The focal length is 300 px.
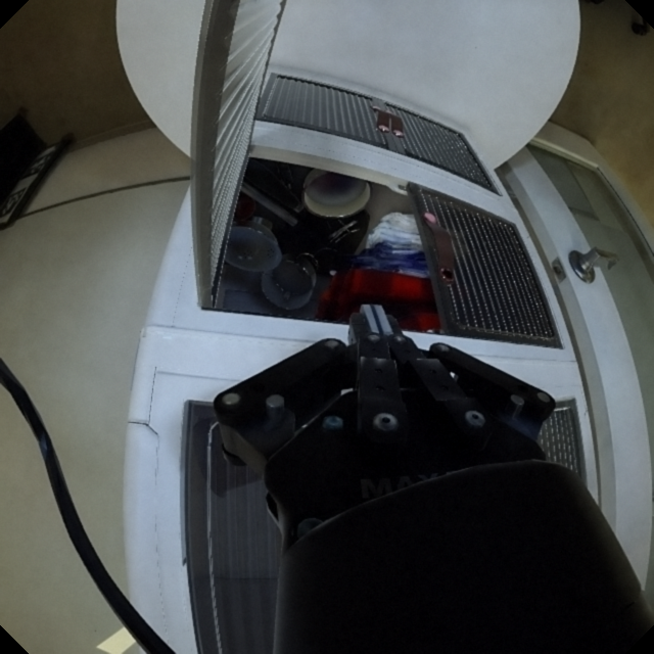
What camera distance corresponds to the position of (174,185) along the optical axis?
2.603 ft

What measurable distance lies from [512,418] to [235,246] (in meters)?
0.43

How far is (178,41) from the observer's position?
1.075 feet

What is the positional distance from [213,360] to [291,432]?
11.1cm

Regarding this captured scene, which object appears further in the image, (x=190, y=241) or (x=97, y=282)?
(x=97, y=282)

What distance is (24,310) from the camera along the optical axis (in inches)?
23.22

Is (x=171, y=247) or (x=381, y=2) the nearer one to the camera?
(x=171, y=247)

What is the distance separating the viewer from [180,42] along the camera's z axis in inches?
13.02

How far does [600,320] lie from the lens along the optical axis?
0.49m

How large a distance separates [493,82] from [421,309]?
1.681 feet

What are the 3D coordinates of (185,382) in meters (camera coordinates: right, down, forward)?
(-0.085, 0.033, 0.167)

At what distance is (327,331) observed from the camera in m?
0.21

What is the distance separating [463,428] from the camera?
0.07 meters

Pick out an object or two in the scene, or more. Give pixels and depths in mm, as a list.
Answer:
- small colander (253, 247): 446 mm

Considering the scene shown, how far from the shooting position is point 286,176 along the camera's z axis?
1.152 feet

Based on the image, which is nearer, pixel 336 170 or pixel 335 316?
pixel 336 170

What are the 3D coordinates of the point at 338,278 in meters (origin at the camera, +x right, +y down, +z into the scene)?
(0.016, -0.064, 0.400)

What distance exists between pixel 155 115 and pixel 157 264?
35.8cm
